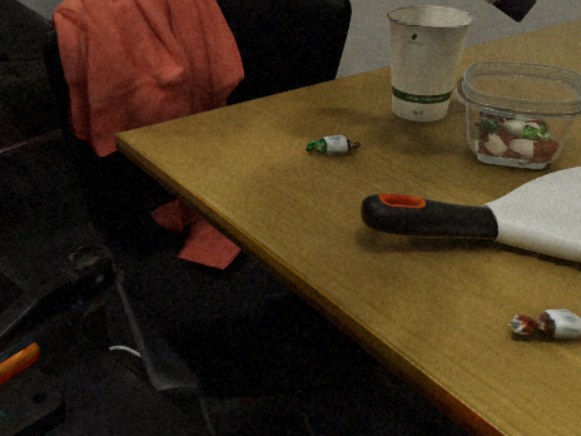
Input: What is the direct line distance between the white paper cup seen at (436, 60) and the coral red garment seen at (124, 69)? No need to be exact.
Output: 42 centimetres
Input: Does pixel (258, 25) appear closer to the camera than pixel (465, 420) in this picture?
Output: No
Input: I want to know how far the plastic container seen at (541, 102) is from the camera. No need to be exact.
Output: 63 centimetres
Input: Distance between pixel (331, 214) and the plastic container seen at (541, 102) please
No need to be exact.
Output: 21 centimetres
Input: Can you estimate how far pixel (465, 420) is from the wrapped candy seen at (547, 325)? No need to be exact.
Output: 9 centimetres
Input: Tell me the distance between the camera and the coral red garment seen at (124, 69). No need to be exact.
Output: 93 centimetres
